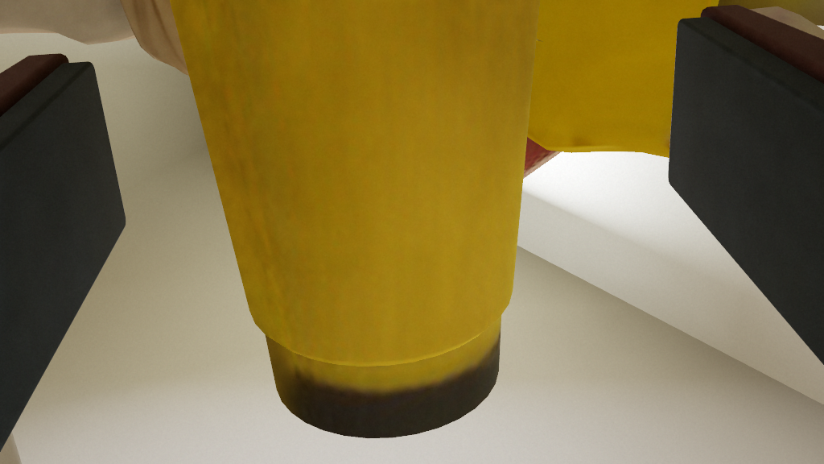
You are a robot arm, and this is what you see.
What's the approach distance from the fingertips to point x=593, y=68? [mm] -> Roughly 162 millimetres.
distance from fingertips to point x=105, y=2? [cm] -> Around 34.2 centimetres, I'd say.
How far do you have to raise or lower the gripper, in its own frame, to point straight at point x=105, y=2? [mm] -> For the arm to point straight at point x=105, y=2, its up/down shift in the gripper's own frame is 45 millimetres down.
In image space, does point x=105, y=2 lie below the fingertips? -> No.
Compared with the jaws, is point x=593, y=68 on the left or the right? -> That's right.
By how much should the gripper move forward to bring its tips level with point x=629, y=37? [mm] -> 153 millimetres ahead.
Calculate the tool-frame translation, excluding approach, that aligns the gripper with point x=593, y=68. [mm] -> In the tool frame, pointing the fingers straight at point x=593, y=68 calls for a shift of 67 millimetres to the right and 38 millimetres down.
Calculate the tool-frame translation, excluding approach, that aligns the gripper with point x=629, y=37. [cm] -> Go 7.4 centimetres to the right and 2.7 centimetres down.
